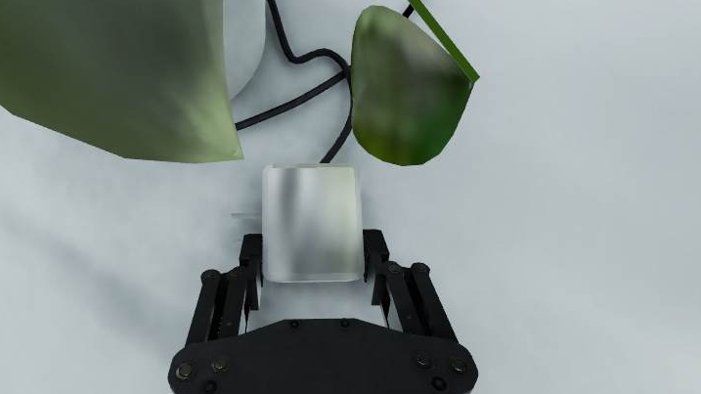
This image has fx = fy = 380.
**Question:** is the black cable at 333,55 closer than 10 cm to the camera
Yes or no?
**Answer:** no

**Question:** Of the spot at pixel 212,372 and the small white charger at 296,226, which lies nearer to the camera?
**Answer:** spot at pixel 212,372

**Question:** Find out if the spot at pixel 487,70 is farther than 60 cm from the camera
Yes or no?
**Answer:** no

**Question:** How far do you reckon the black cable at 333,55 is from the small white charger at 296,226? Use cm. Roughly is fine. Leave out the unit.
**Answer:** 11

